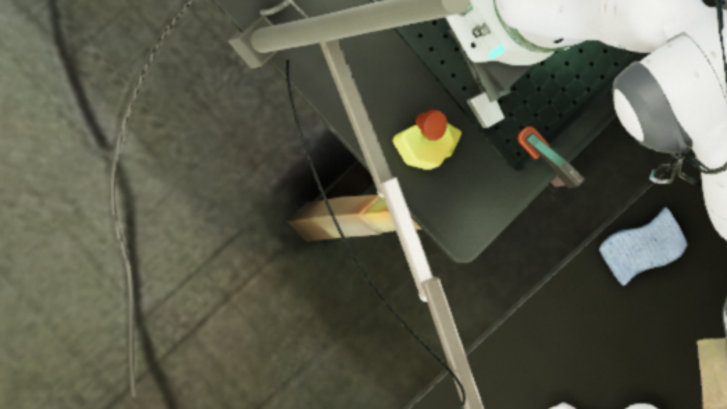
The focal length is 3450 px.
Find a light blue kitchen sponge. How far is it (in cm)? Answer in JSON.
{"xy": [633, 246], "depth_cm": 486.5}
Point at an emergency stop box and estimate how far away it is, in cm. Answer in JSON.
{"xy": [424, 152], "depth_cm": 461.8}
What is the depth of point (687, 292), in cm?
490.5
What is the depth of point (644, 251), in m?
4.87
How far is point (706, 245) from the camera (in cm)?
491.3
